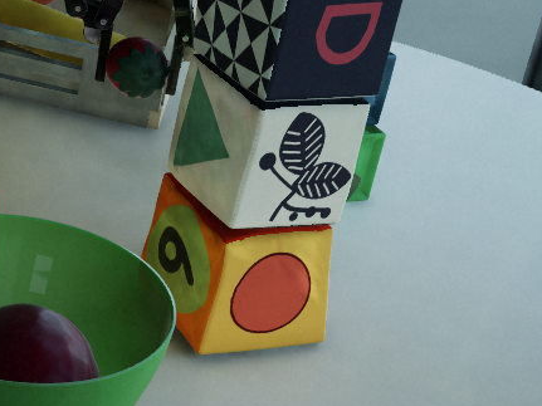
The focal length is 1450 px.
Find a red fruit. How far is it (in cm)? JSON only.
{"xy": [125, 62], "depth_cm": 99.1}
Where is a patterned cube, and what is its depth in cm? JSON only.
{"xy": [320, 38], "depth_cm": 75.6}
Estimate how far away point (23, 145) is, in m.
1.030
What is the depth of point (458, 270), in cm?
100.2
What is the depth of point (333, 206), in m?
0.822
